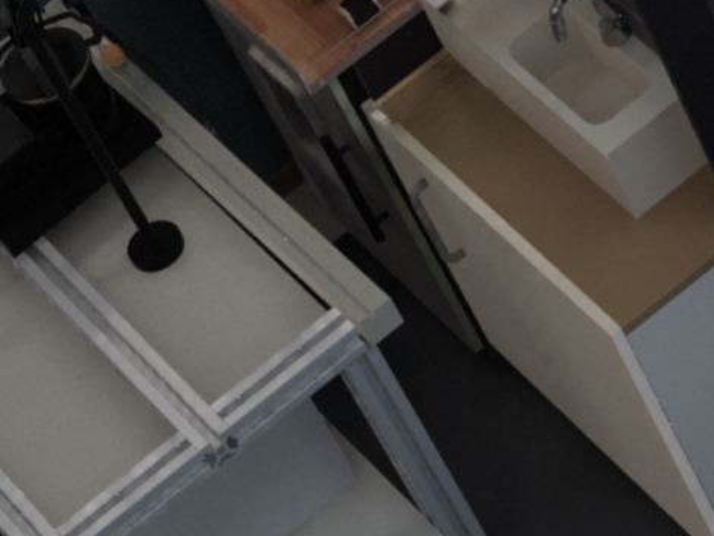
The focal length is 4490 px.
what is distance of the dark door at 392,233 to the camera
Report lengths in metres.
about 4.88 meters
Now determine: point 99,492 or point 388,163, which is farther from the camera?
point 388,163
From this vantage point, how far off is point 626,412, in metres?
about 4.54 meters
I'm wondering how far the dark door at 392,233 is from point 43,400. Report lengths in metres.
about 0.54 meters
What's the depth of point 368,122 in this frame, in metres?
about 4.88 meters
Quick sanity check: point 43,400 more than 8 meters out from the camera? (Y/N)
N
